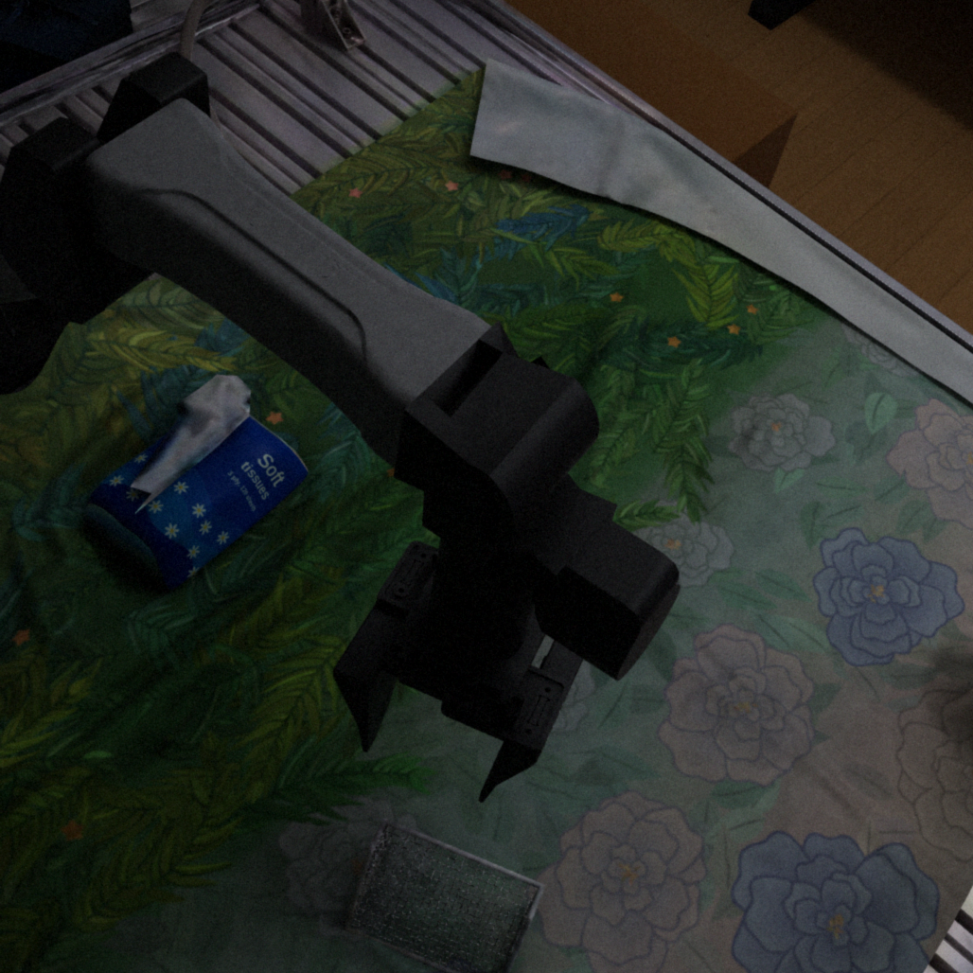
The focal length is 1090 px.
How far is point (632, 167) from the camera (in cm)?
110.2
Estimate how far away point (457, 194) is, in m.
1.050
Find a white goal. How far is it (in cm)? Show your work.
Position in the image: (380, 850)
Edges: (360, 872), (523, 940)
Size in the image = √((523 − 360)² + (940 − 872)²) = 177 px
Physical size ≈ 11.1 cm
Depth = focal length × physical size / size in the image = 1090 × 11.1 / 177 = 68.4 cm
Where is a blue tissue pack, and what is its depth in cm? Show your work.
Position in the image: (179, 471)
Edges: (117, 550), (262, 424)
Size in the image = √((262 − 117)² + (550 − 424)²) = 192 px
Physical size ≈ 14.1 cm
Depth = focal length × physical size / size in the image = 1090 × 14.1 / 192 = 80.0 cm
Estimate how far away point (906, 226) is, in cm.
227.2
